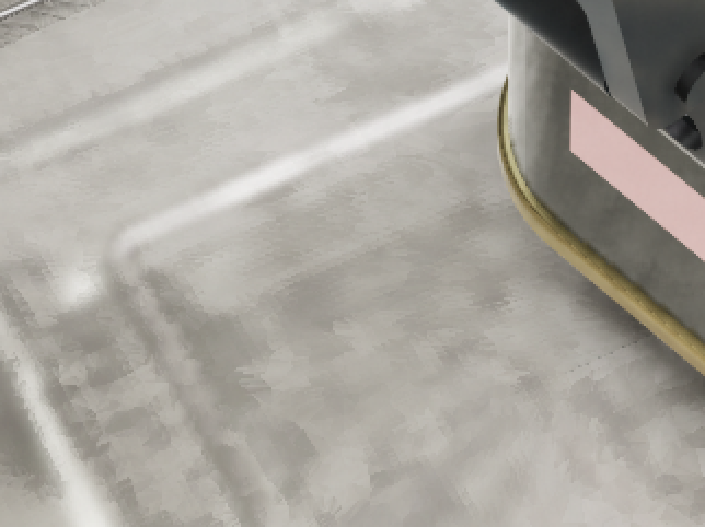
<question>What distance separates the point at x=130, y=436 from the camera?</question>
<answer>58.1 cm</answer>
<question>What distance separates the point at x=357, y=329 from the camera?</question>
<answer>58.8 cm</answer>
<question>What distance separates the point at x=513, y=31 from the camera?</question>
<answer>55.5 cm</answer>
<question>What distance separates the point at x=224, y=521 from the camera?</question>
<answer>57.5 cm</answer>
<question>What distance separates the point at x=193, y=280 from the camera?</question>
<answer>59.2 cm</answer>
<question>What distance separates the point at x=99, y=366 from the camera?</question>
<answer>58.6 cm</answer>
<question>Tell me how far into the scene the point at x=655, y=499 sits, measured from the camera.</question>
<answer>57.7 cm</answer>
<question>Any idea how far the point at x=130, y=436 is from the point at x=655, y=499?</question>
<answer>5.9 cm</answer>
